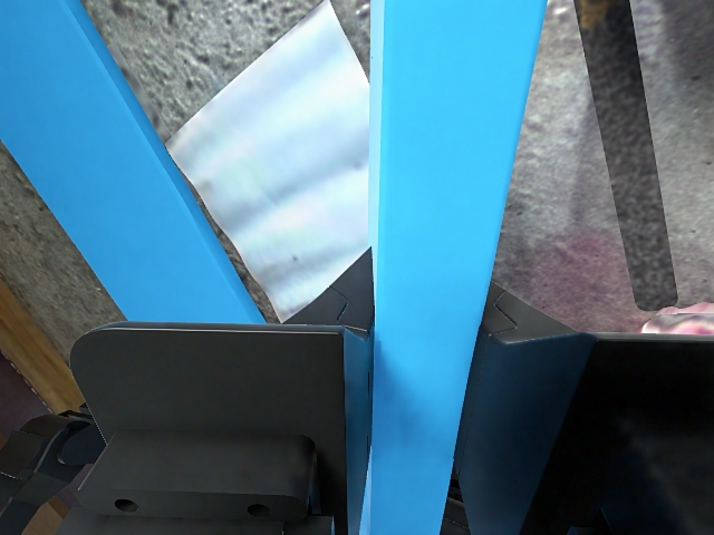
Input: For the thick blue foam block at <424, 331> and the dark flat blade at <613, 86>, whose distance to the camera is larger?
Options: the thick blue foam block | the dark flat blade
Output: the dark flat blade
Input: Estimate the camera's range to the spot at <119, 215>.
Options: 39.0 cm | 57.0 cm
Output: 39.0 cm
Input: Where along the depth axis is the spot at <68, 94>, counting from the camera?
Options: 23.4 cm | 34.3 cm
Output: 34.3 cm
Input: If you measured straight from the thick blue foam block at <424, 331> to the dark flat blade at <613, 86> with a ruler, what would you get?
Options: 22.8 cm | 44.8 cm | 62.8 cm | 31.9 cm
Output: 22.8 cm
